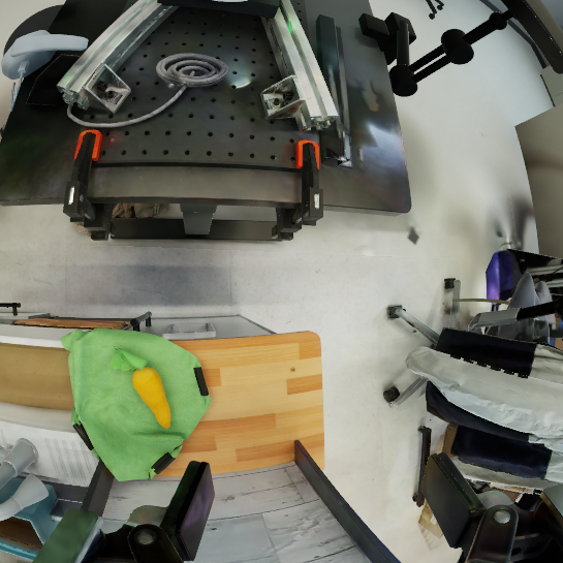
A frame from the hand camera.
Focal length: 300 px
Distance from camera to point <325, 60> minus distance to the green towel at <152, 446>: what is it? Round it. My estimate is -5cm.
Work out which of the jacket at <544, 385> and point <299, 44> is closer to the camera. Point <299, 44> sits closer.
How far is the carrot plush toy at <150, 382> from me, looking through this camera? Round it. 38cm, roughly.
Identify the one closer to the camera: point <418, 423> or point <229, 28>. Should be point <229, 28>.
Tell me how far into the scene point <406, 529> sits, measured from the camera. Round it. Its depth is about 125cm.
